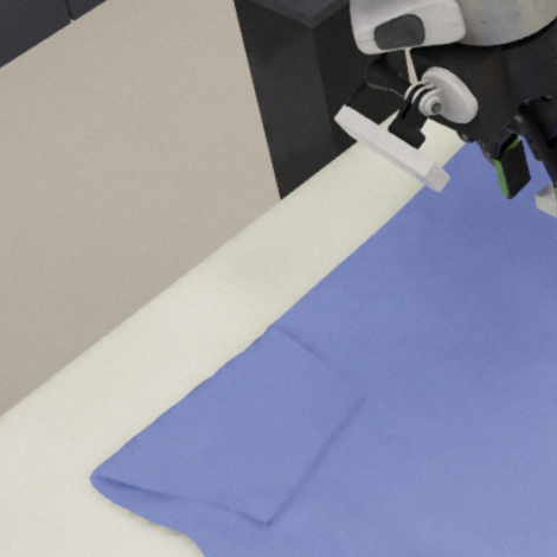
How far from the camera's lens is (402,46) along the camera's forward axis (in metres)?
0.968

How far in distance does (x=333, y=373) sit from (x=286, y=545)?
0.156 m

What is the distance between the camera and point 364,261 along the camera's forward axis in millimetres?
1278

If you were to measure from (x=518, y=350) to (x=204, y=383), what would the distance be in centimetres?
23.0

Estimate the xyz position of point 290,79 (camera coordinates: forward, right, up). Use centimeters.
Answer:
(170.8, 1.3, 20.6)

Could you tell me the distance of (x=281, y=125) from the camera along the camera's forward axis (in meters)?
1.778

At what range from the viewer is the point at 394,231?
1298 mm

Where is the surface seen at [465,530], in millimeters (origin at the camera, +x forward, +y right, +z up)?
(1066, 122, -164)

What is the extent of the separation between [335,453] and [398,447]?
0.145ft

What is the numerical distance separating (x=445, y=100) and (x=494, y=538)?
289 mm

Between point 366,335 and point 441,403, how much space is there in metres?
0.092

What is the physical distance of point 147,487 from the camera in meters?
1.142

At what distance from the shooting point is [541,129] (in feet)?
3.380

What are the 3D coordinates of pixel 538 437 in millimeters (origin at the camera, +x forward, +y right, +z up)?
(1112, 177, -108)

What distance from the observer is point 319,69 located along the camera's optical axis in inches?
65.16

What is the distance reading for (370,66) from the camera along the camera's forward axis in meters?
0.991

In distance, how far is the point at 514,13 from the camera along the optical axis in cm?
93.6

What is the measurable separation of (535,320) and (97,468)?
0.334 m
